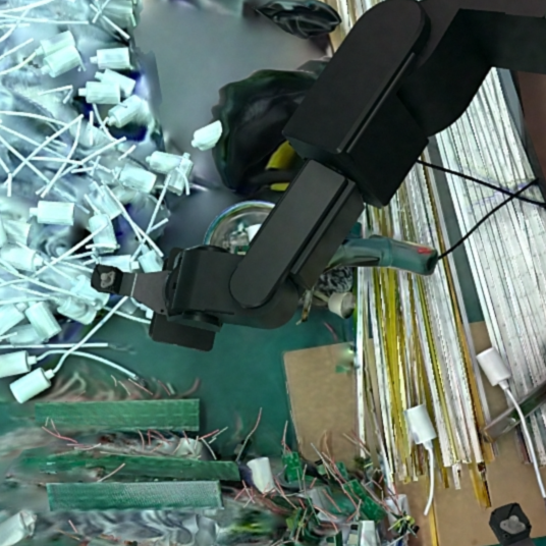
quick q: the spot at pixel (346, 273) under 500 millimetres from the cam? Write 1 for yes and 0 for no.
0
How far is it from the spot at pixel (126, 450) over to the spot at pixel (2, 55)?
519 millimetres.
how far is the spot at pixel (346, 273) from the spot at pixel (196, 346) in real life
257 millimetres.
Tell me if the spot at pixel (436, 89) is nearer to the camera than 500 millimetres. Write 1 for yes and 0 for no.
0
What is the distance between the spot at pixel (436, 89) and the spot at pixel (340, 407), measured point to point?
418 millimetres.
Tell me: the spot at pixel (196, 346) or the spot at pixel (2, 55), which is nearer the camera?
The spot at pixel (196, 346).
